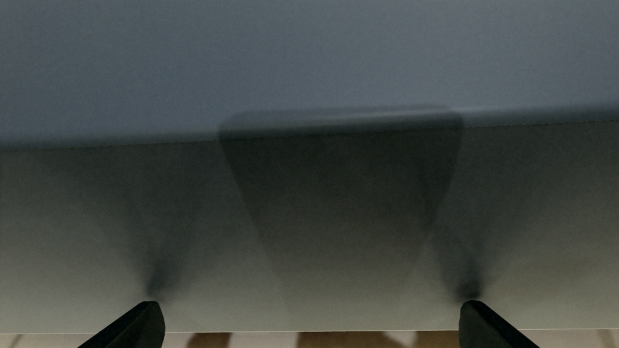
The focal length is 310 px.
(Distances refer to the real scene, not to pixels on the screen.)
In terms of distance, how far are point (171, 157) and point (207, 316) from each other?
0.285ft

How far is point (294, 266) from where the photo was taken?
0.08 meters

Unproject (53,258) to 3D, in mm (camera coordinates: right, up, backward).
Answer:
(-62, -20, -75)

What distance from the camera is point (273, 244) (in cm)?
6.8

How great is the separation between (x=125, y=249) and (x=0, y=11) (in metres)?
0.06

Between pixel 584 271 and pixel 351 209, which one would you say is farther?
pixel 584 271

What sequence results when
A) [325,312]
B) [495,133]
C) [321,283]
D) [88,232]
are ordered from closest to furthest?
[495,133]
[88,232]
[321,283]
[325,312]

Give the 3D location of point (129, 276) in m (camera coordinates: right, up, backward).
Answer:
(-0.048, -0.028, -0.084)

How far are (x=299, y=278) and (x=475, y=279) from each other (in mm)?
47

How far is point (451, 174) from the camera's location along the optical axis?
49 millimetres

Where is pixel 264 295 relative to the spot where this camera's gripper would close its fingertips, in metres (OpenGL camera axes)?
(-0.014, 0.007, 0.003)

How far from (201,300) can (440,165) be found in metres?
0.09

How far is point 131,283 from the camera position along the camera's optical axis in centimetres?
8.8

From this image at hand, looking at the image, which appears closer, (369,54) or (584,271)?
(369,54)

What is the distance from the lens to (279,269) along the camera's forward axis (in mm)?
79

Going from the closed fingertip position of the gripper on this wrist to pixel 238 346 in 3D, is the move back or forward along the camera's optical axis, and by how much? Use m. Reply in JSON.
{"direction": "forward", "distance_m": 0.056}

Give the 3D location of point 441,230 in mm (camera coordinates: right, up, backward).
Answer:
(27, -11, -63)

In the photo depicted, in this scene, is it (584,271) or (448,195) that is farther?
(584,271)

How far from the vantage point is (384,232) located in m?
0.06

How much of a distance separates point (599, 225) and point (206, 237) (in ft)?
0.26

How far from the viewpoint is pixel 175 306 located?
0.10 metres

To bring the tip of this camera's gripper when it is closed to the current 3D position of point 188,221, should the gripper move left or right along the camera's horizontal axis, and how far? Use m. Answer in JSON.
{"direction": "left", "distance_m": 0.024}

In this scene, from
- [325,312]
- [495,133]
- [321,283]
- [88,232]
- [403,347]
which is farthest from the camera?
[403,347]

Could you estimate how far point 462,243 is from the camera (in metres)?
0.07

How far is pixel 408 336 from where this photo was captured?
0.16 metres

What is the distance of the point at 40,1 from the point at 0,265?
0.216ft

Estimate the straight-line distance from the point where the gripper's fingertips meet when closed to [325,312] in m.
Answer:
0.01
